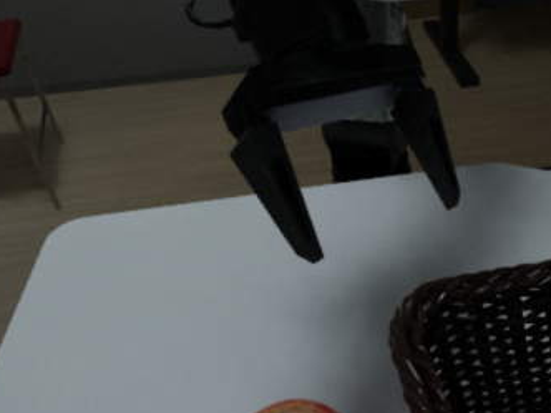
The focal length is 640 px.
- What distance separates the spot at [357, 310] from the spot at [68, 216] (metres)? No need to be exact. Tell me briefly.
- Estimated: 1.6 m.
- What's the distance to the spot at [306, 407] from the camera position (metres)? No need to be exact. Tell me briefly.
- Roughly 0.3 m from the viewpoint.
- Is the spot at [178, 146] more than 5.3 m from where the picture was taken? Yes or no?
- no
